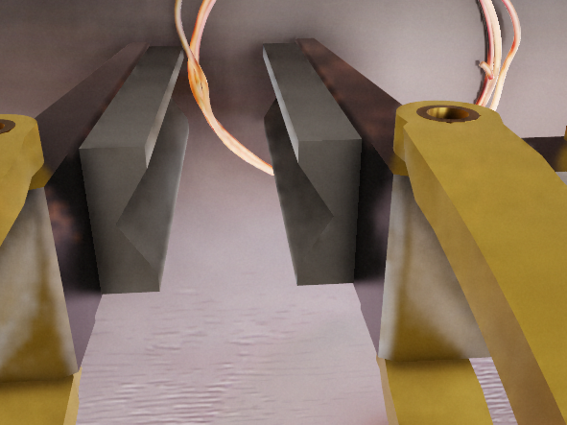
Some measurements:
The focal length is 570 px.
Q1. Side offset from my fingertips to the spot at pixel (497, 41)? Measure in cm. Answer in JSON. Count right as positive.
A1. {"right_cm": 6.5}

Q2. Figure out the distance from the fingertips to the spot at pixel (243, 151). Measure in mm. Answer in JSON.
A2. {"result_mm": 18}

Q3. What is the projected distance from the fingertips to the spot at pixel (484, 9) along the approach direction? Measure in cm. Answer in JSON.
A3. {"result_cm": 0.7}

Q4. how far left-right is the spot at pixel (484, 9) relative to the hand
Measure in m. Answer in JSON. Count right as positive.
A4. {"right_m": 0.061}

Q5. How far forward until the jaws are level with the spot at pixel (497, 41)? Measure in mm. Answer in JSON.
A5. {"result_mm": 6}

